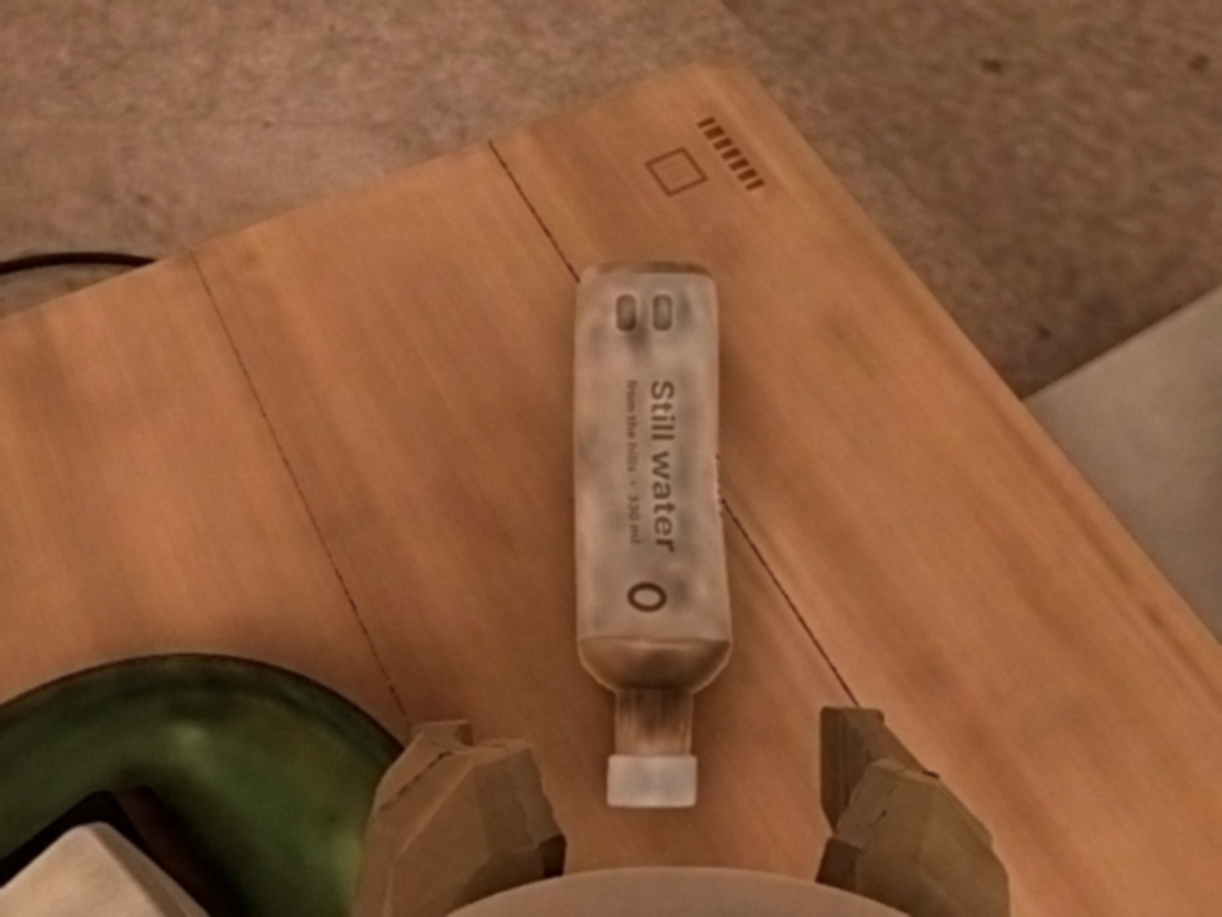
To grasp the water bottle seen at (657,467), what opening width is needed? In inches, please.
The water bottle seen at (657,467): about 2.1 inches.
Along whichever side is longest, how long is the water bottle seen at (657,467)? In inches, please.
Roughly 7.3 inches.
